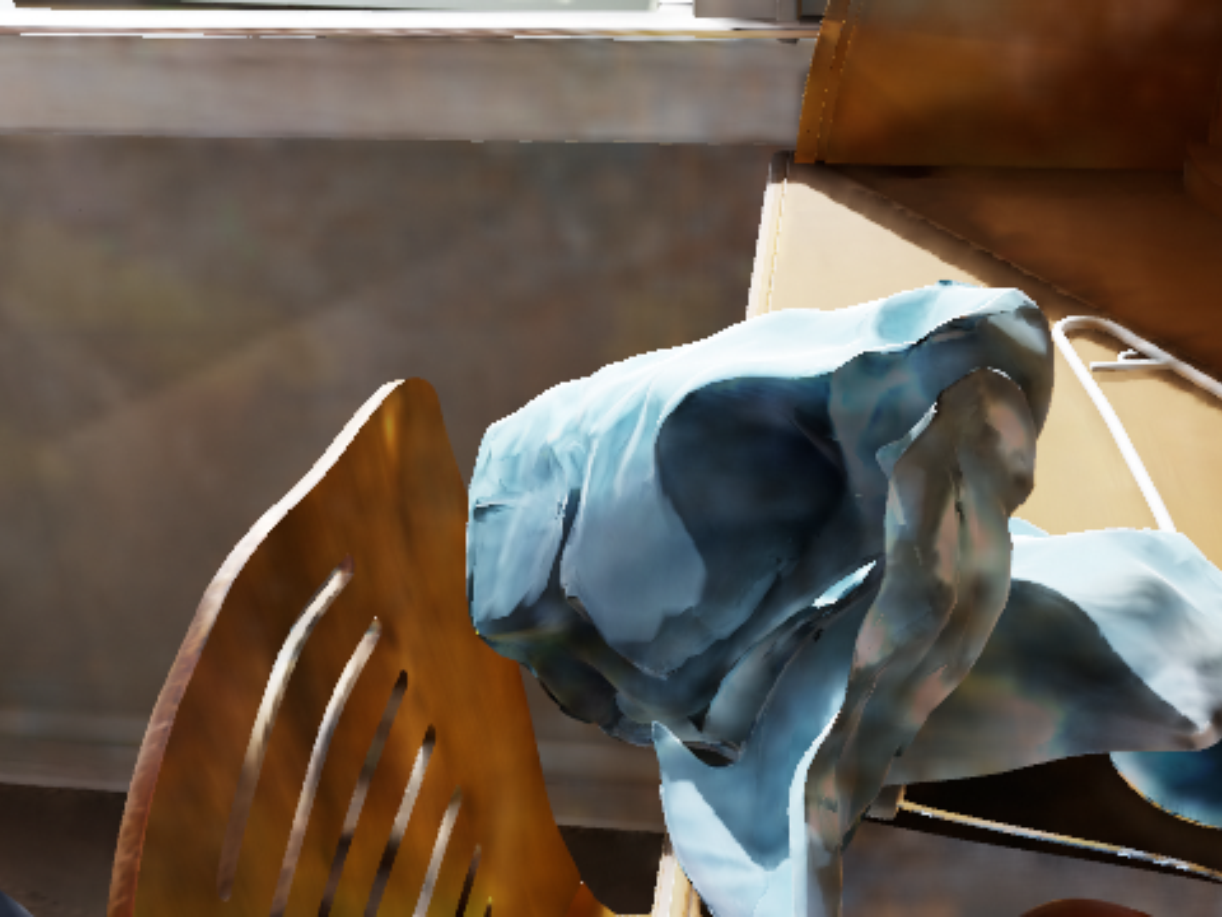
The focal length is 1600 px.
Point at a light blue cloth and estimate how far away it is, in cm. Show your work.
Location: (833, 487)
Endpoints: (740, 323), (949, 779)
Apparent span = √((949 − 740)² + (779 − 323)²) = 502 px
Real span ≈ 18.5 cm
Distance from the camera = focal length × real span / apparent span = 1600 × 18.5 / 502 = 59.0 cm
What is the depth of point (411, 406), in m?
0.819
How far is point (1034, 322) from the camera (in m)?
0.562
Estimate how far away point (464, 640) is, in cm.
86.7
